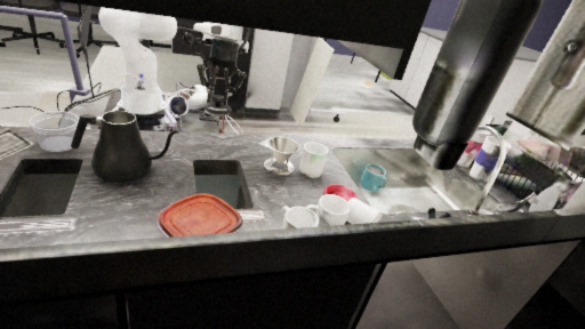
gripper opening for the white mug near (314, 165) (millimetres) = 74
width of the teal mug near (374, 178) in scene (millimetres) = 102
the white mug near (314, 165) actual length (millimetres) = 118
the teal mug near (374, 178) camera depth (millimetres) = 1337
